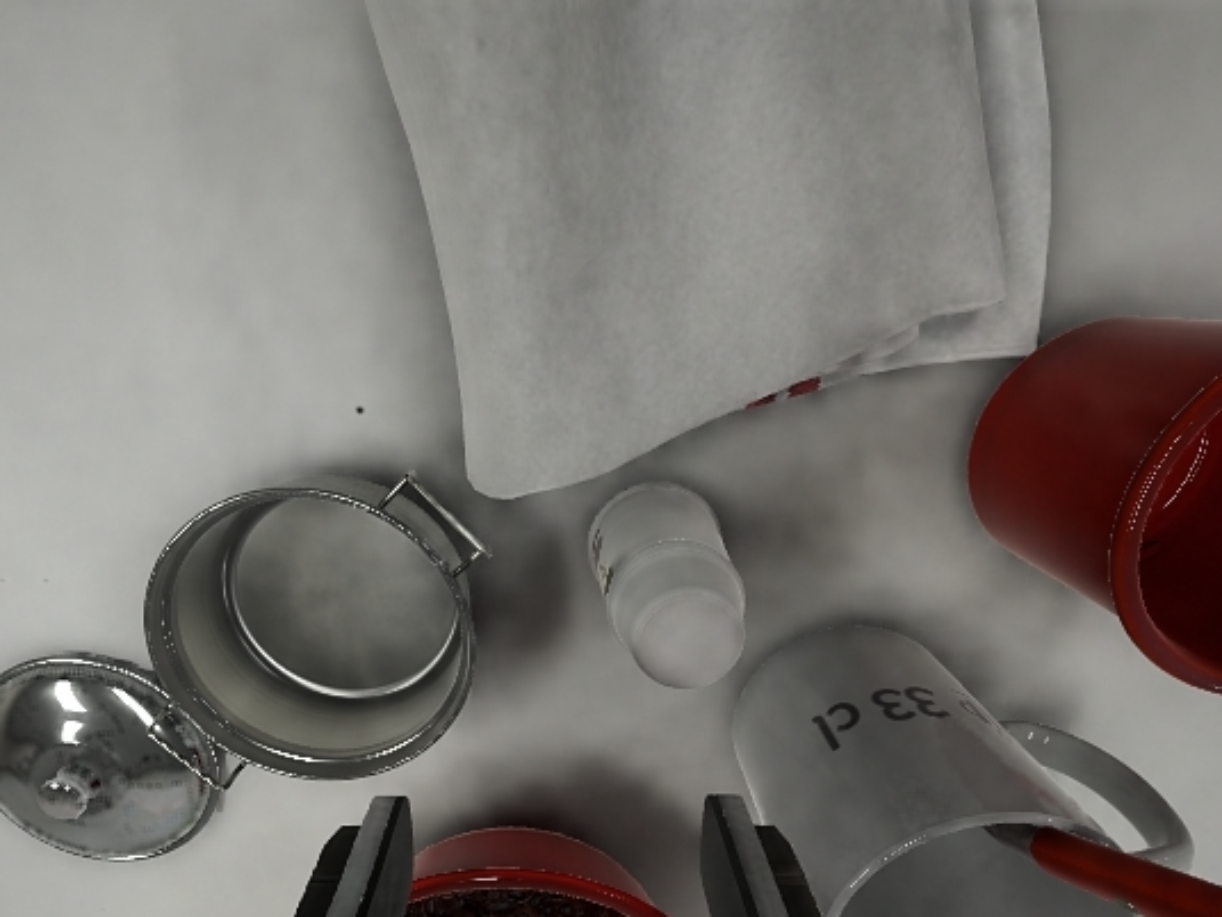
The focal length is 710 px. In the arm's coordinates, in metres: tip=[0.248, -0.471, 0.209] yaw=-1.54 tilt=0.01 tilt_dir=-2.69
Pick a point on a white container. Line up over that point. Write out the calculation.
White container: pixel (678, 569)
Where the gripper would land: (556, 597)
Offset right in the image ≈ 0.030 m
Offset up in the image ≈ 0.036 m
Image right, in the arm's axes = (cos(yaw), sin(yaw)) = (cos(-1.54), sin(-1.54)) = (0.031, -1.000)
Image up, in the arm's axes = (-sin(yaw), cos(yaw)) = (1.000, 0.031)
Move = offset right × image right + offset up × image up = 0.030 × (0.031, -1.000) + 0.036 × (1.000, 0.031) = (0.037, -0.029) m
Goal = tip + move = (0.248, -0.471) + (0.037, -0.029) = (0.285, -0.500) m
Distance to move = √(0.037² + (-0.029)²) = 0.047 m
Already lined up (within 0.02 m)? 0.047 ≥ 0.02, so no
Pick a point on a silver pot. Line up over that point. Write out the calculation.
Silver pot: pixel (286, 626)
Where the gripper would land: (556, 597)
Offset right in the image ≈ -0.097 m
Offset up in the image ≈ -0.010 m
Image right, in the arm's axes = (cos(yaw), sin(yaw)) = (cos(-1.54), sin(-1.54)) = (0.031, -1.000)
Image up, in the arm's axes = (-sin(yaw), cos(yaw)) = (1.000, 0.031)
Move = offset right × image right + offset up × image up = -0.097 × (0.031, -1.000) + (-0.010) × (1.000, 0.031) = (-0.013, 0.097) m
Goal = tip + move = (0.248, -0.471) + (-0.013, 0.097) = (0.235, -0.374) m
Distance to move = √((-0.013)² + 0.097²) = 0.098 m
Already lined up (within 0.02 m)? 0.098 ≥ 0.02, so no
